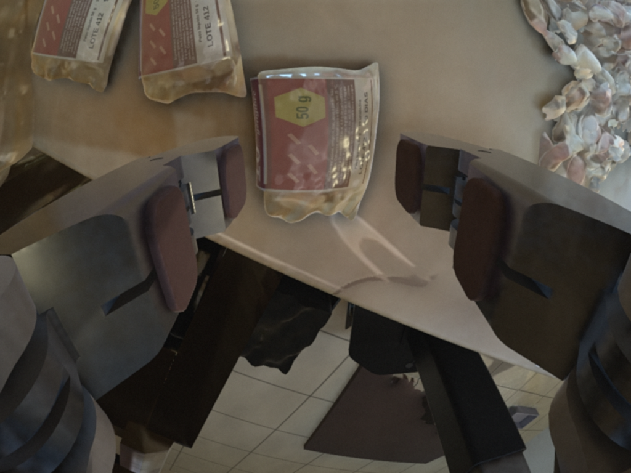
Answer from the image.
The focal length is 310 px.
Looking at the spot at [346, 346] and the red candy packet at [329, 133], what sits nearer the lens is the red candy packet at [329, 133].
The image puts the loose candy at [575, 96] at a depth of 15.2 cm.
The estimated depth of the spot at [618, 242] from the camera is 3.5 cm.
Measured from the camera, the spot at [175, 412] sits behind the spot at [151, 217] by 9.1 cm.
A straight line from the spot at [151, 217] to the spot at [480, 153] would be 9.6 cm long.
